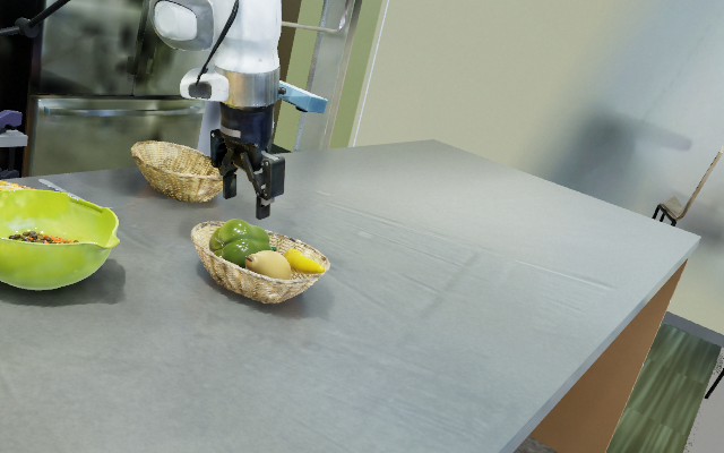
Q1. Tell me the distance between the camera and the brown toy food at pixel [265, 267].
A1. Looks like 94.9 centimetres.

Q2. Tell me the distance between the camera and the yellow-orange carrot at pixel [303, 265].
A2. Looks like 96.6 centimetres.

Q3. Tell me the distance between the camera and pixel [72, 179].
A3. Looks like 128.5 centimetres.

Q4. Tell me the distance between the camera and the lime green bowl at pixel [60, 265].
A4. Looks like 83.1 centimetres.

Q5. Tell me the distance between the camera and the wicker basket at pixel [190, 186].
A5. Looks like 128.2 centimetres.

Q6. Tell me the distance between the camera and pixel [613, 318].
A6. Looks like 127.5 centimetres.

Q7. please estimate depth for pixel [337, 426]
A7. I'd say 76.6 centimetres.

